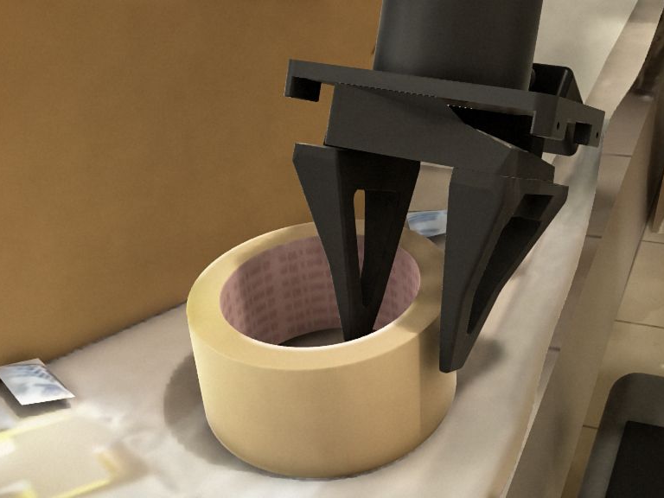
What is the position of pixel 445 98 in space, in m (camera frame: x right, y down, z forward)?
(0.037, -0.049, 0.324)

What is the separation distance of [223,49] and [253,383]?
0.166 m

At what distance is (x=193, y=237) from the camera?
0.471 metres

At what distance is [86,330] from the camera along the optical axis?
454 millimetres

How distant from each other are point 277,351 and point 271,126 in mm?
156

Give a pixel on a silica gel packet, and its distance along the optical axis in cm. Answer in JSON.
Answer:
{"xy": [47, 387], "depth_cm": 41.8}

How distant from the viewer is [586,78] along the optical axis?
2.292 ft

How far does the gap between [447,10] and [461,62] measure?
1.8 cm

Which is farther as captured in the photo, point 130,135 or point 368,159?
point 130,135

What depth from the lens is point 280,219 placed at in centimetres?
50.0

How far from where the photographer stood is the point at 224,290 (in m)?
0.396

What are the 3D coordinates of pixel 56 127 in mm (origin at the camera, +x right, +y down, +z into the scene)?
(-112, -50, 408)

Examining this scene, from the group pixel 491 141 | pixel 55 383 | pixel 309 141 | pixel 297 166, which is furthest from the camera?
pixel 309 141

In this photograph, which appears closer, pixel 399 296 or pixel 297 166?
pixel 297 166

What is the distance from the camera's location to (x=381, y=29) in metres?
0.348

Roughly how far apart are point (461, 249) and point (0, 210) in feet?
0.637

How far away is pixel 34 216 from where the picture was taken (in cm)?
41.7

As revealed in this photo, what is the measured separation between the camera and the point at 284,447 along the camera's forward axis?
360 millimetres
